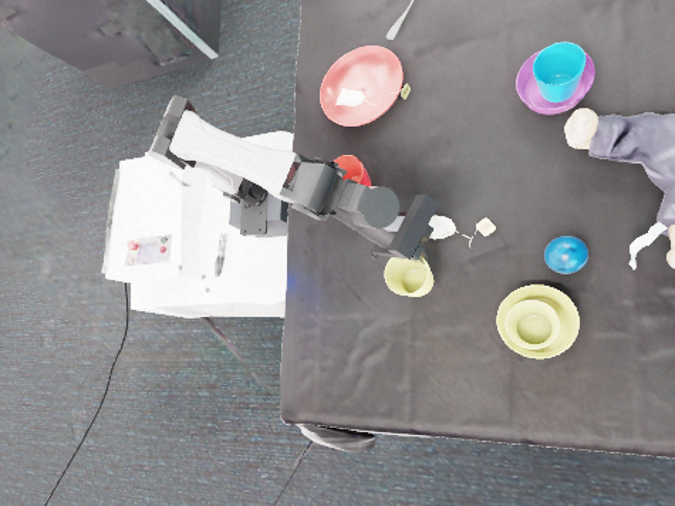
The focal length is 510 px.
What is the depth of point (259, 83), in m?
1.955
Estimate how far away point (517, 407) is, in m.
0.854
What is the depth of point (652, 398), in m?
0.769
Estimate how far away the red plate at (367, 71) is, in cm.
102.6
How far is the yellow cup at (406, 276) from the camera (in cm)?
86.1
